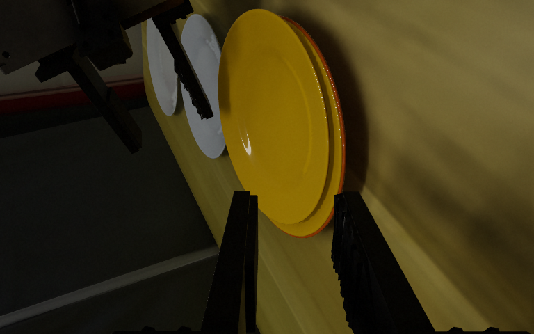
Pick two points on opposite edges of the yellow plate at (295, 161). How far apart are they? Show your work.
Physical size ≈ 14.2 cm
Opposite edges: (252, 9), (295, 224)
Size in pixels = √((295 − 252)² + (224 − 9)²) = 219 px
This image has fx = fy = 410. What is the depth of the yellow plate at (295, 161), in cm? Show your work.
Depth = focal length × physical size / size in pixels = 410 × 14.2 / 219 = 26.6 cm
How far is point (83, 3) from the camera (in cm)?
24.8
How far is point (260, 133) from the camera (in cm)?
30.6
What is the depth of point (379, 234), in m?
0.132
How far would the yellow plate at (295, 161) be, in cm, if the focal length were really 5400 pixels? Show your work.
Depth = focal length × physical size / size in pixels = 5400 × 14.2 / 219 = 350.1 cm
